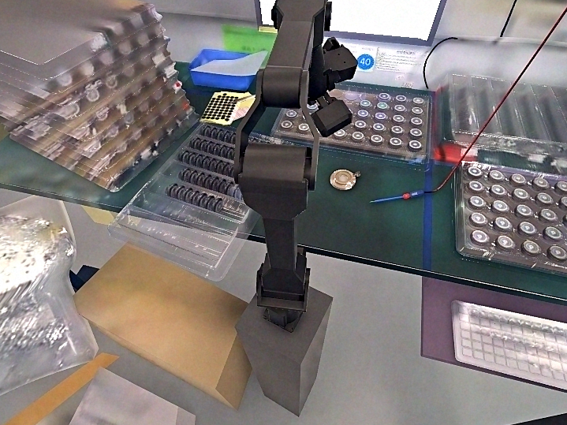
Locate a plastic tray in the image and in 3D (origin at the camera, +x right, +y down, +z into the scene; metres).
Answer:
(79, 55), at (-0.401, -0.308, 0.662)

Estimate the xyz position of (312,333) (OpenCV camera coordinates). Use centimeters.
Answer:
(5.4, 22.3, 61.7)

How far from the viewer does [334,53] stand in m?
0.584

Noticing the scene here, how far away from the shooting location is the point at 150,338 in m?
0.946

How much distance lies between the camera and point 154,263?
3.586 feet

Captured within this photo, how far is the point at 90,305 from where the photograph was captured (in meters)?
1.012

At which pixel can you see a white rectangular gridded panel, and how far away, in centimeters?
(531, 360), 63.7 centimeters

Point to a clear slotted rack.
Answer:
(157,223)

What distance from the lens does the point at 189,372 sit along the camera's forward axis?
0.888 m

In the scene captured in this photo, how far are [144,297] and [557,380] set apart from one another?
1.017m

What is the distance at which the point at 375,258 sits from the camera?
27.80 inches

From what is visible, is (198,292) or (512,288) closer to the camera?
(512,288)

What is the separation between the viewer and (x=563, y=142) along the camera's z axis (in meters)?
0.814

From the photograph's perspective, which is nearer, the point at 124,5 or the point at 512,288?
the point at 512,288

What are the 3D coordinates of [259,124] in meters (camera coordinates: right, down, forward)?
(-0.070, -0.261, 0.993)

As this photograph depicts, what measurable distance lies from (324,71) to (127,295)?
87.3 centimetres

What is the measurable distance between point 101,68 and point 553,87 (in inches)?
46.27

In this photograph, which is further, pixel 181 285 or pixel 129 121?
pixel 181 285

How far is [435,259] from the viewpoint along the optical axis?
700 mm

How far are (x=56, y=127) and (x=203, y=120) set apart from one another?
1.227 feet
